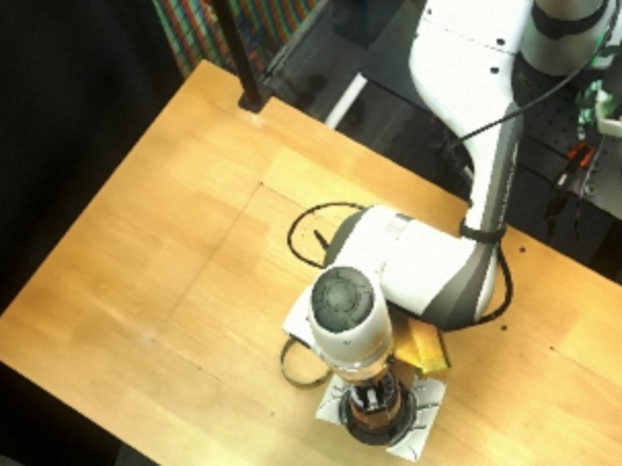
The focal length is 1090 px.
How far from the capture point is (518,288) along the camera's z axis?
166.0 centimetres

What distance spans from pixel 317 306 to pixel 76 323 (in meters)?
0.694

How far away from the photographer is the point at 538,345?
1.621m

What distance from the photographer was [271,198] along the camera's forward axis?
1.769 m

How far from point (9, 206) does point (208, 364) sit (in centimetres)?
41.1

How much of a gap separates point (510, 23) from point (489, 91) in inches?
2.82

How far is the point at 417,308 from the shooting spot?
46.82 inches

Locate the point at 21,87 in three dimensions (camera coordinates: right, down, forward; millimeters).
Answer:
(-431, -218, 1677)

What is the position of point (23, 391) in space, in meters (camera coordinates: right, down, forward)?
(-0.494, 0.273, 1.932)

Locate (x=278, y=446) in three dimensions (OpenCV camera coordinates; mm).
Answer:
(-47, 314, 1612)

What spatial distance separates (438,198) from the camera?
5.689 ft

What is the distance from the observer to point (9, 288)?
181.6 centimetres

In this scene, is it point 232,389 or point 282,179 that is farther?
point 282,179

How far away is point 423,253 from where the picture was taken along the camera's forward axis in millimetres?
1173

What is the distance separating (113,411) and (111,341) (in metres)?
0.110

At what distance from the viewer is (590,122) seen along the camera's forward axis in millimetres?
1740

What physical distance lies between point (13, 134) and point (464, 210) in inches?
27.76

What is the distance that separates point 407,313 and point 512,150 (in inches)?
9.91

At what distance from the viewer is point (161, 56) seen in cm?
212.4
